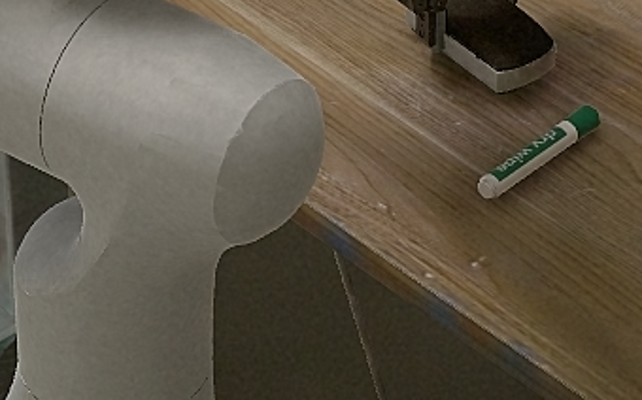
* **point (253,261)/the green marker pen at (573,129) farther from lens:** point (253,261)
* **the whiteboard eraser at (503,38) camera depth:** 2.30 metres
* **sensor-to-point (427,323) distance:** 3.43 metres
* **nearer item, point (578,27) vs point (119,325):** point (119,325)
* **point (416,191) camera range:** 2.22 metres
* **distance camera to point (372,195):** 2.21 metres
* **camera-to-point (522,127) distance:** 2.27 metres
